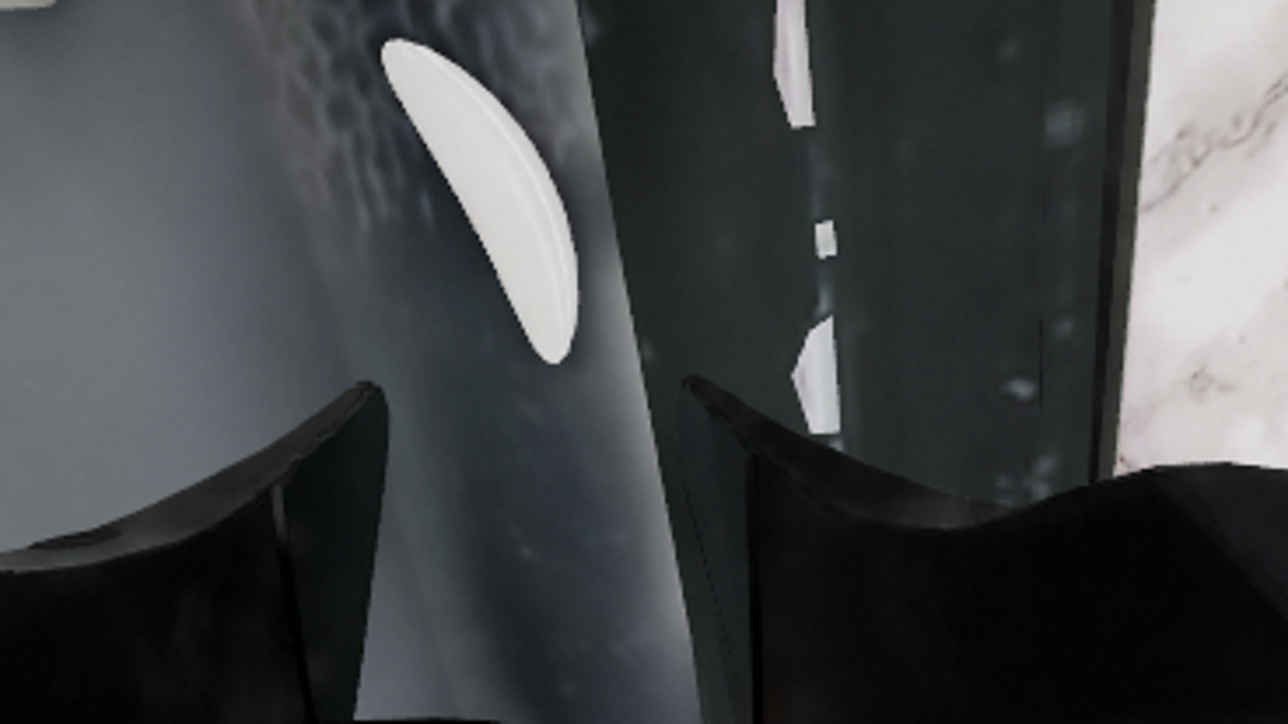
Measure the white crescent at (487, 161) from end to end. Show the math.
Real size: about 9.6 cm
Edges: (425, 45), (576, 324)
Apparent size = sqrt((576 - 425)^2 + (324 - 45)^2) = 317 px
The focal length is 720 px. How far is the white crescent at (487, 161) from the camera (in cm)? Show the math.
Depth = focal length * real size / apparent size = 720 * 9.6 / 317 = 21.8 cm
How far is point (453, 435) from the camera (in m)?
0.286
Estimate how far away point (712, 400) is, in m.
0.130
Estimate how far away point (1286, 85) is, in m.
0.179
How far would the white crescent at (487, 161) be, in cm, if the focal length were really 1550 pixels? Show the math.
Depth = focal length * real size / apparent size = 1550 * 9.6 / 317 = 46.9 cm
